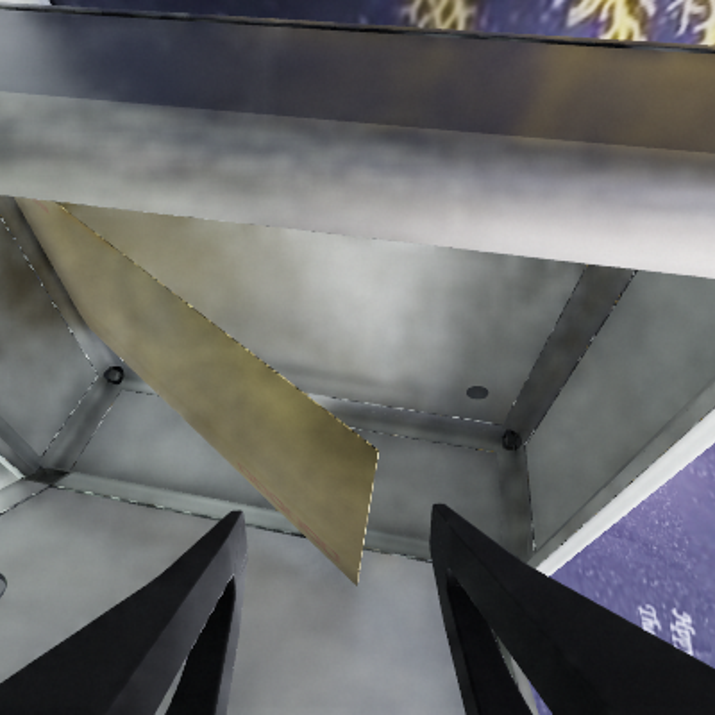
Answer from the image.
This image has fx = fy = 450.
the brown paper envelope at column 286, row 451 depth along approach from the gripper tips: 0.031m
finger alignment to the brown paper envelope: 0.015m to the left, then 0.002m up
the surface at column 328, row 639 lateral position vs fingertips: 0.003m to the left
